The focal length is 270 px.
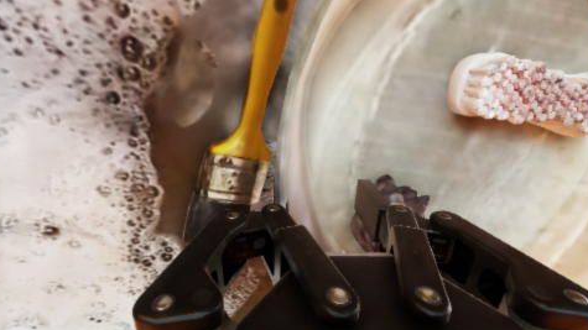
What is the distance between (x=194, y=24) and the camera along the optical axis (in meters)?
0.174

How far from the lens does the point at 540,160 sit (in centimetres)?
27.2

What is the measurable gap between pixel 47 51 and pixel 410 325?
0.771 feet

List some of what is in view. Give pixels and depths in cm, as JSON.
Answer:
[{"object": "pink scrub brush", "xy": [576, 116], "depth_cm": 22.1}, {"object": "yellow paintbrush", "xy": [222, 189], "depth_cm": 20.9}]

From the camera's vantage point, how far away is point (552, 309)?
0.080m

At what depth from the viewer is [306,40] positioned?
11.2cm

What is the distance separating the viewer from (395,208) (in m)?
0.131

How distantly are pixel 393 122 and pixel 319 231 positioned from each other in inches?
4.27

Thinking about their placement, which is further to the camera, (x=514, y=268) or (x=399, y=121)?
(x=399, y=121)

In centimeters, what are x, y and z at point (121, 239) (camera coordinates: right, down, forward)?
(-14.4, 6.2, 21.7)

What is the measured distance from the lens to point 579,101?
215 mm

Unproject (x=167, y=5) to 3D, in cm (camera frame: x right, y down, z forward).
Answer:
(-8.2, -10.3, 16.7)

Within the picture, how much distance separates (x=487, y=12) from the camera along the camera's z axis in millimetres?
215

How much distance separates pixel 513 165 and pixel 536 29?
120 mm

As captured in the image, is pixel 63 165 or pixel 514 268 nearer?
pixel 514 268

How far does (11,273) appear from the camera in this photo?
20.4 centimetres

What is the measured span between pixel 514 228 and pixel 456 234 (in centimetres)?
24.5

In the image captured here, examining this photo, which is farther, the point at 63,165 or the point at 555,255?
the point at 555,255
